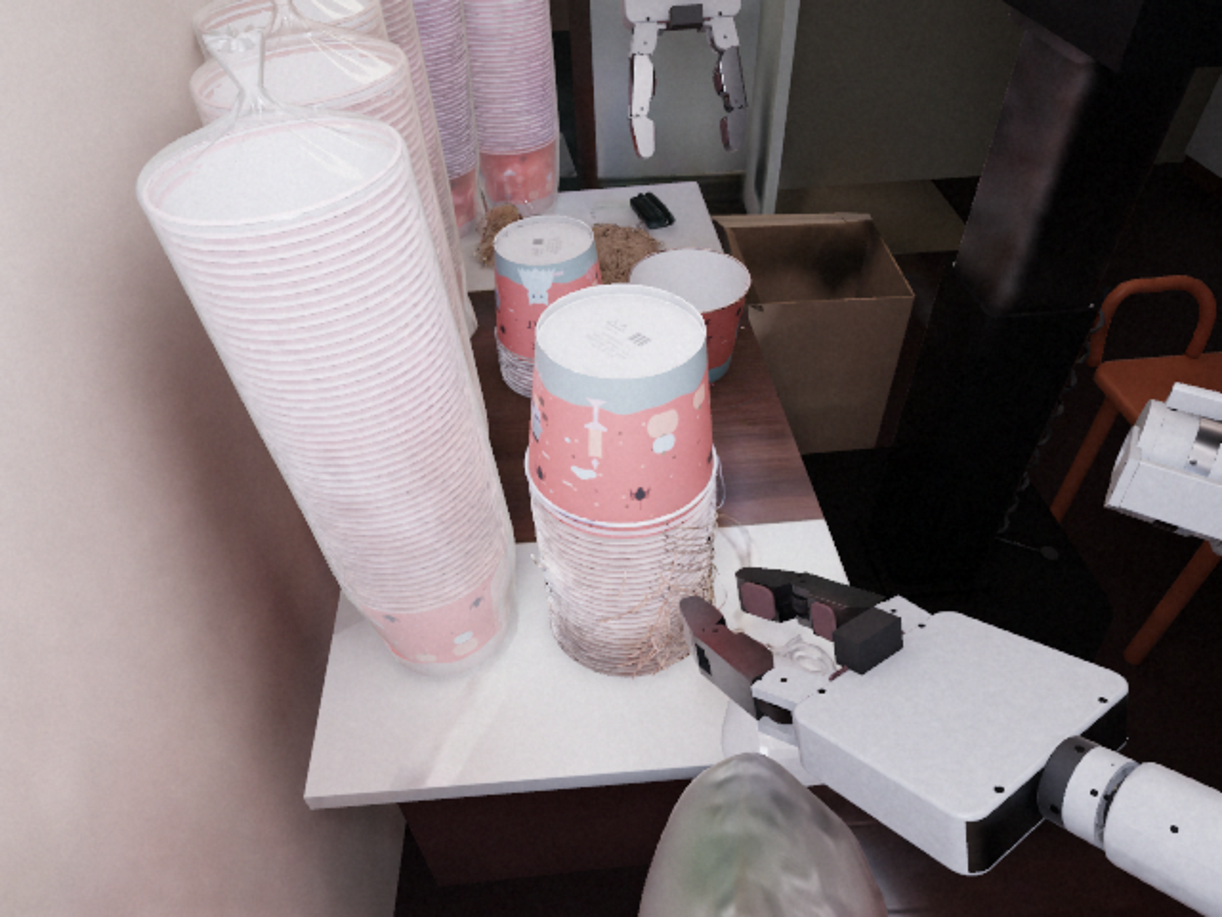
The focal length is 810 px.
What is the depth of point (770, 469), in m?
1.01
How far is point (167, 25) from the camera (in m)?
0.69
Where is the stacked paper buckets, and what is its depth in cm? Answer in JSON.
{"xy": [610, 428], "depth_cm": 59.5}
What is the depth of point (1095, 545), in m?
1.69
